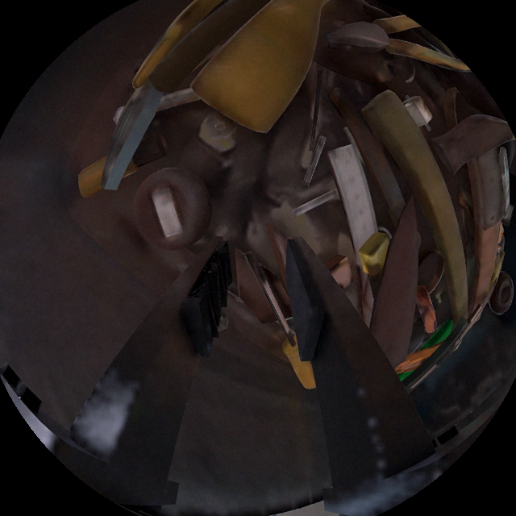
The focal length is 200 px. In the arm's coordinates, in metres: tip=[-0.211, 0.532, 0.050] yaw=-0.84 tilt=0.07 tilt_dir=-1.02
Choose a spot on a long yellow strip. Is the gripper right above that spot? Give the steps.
Long yellow strip: pixel (403, 148)
Spot straight below the gripper: (255, 238)
Offset right in the picture ≈ 0.085 m
Offset up in the picture ≈ 0.061 m
Picture right, in the arm's axes = (cos(yaw), sin(yaw)) = (cos(-0.84), sin(-0.84)) = (0.667, -0.745)
Picture up, in the arm's axes = (-sin(yaw), cos(yaw)) = (0.745, 0.667)
Move = offset right × picture right + offset up × picture up = 0.085 × (0.667, -0.745) + 0.061 × (0.745, 0.667) = (0.102, -0.023) m
Target = tip + move = (-0.211, 0.532) + (0.102, -0.023) = (-0.109, 0.509) m
Length of the move = √(0.102² + (-0.023)²) = 0.105 m
Lined up (within 0.02 m)? 0.105 ≥ 0.02, so no
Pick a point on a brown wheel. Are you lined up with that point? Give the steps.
Brown wheel: pixel (163, 223)
Spot straight below the gripper: (255, 238)
Offset right in the picture ≈ -0.050 m
Offset up in the picture ≈ 0.014 m
Picture right, in the arm's axes = (cos(yaw), sin(yaw)) = (cos(-0.84), sin(-0.84)) = (0.667, -0.745)
Picture up, in the arm's axes = (-sin(yaw), cos(yaw)) = (0.745, 0.667)
Move = offset right × picture right + offset up × picture up = -0.050 × (0.667, -0.745) + 0.014 × (0.745, 0.667) = (-0.023, 0.047) m
Target = tip + move = (-0.211, 0.532) + (-0.023, 0.047) = (-0.234, 0.579) m
Length of the move = √((-0.023)² + 0.047²) = 0.052 m
Lined up (within 0.02 m)? 0.052 ≥ 0.02, so no
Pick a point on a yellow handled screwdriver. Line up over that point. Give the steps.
Yellow handled screwdriver: pixel (306, 372)
Spot straight below the gripper: (255, 238)
Offset right in the picture ≈ 0.039 m
Offset up in the picture ≈ -0.101 m
Picture right, in the arm's axes = (cos(yaw), sin(yaw)) = (cos(-0.84), sin(-0.84)) = (0.667, -0.745)
Picture up, in the arm's axes = (-sin(yaw), cos(yaw)) = (0.745, 0.667)
Move = offset right × picture right + offset up × picture up = 0.039 × (0.667, -0.745) + (-0.101) × (0.745, 0.667) = (-0.049, -0.096) m
Target = tip + move = (-0.211, 0.532) + (-0.049, -0.096) = (-0.260, 0.436) m
Length of the move = √((-0.049)² + (-0.096)²) = 0.108 m
Lined up already (within 0.02 m)? 0.108 ≥ 0.02, so no
